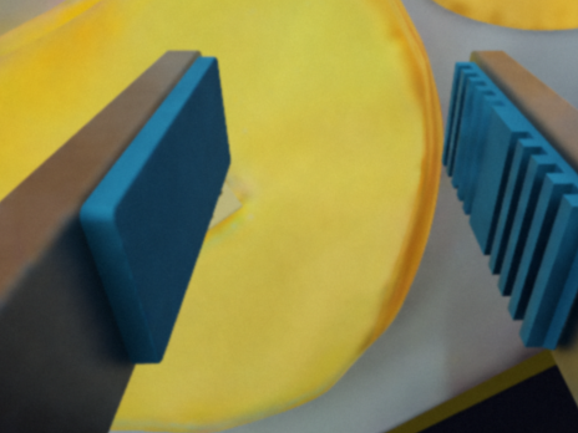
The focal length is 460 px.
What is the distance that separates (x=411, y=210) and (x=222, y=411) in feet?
0.40

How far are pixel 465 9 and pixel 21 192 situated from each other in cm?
21.6

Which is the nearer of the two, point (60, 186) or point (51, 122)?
point (60, 186)

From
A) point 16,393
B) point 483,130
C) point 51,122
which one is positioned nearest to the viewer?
point 16,393

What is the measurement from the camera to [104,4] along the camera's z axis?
0.500ft

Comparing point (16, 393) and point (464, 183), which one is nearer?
point (16, 393)

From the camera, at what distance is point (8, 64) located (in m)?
0.16

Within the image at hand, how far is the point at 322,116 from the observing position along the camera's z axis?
0.15m

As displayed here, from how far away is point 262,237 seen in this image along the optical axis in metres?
0.16

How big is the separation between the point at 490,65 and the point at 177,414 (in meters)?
0.19

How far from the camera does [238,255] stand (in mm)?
164

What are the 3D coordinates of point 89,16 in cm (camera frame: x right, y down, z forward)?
(-6.5, -6.7, 15.4)

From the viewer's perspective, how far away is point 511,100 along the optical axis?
0.06 m

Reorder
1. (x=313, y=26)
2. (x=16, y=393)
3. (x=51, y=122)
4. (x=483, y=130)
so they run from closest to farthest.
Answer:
1. (x=16, y=393)
2. (x=483, y=130)
3. (x=313, y=26)
4. (x=51, y=122)

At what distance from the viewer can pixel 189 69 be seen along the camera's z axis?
7.3 cm

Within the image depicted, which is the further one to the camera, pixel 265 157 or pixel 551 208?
pixel 265 157

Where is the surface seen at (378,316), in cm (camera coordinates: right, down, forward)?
(3.7, 4.0, 18.6)

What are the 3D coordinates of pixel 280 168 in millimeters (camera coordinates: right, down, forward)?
(-2, -17, 154)

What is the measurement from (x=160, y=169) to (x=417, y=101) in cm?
11.5

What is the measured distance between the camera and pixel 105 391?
0.05 meters

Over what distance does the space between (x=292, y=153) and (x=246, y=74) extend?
30mm

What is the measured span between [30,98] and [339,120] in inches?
4.16

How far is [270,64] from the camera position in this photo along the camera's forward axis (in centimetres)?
14.6
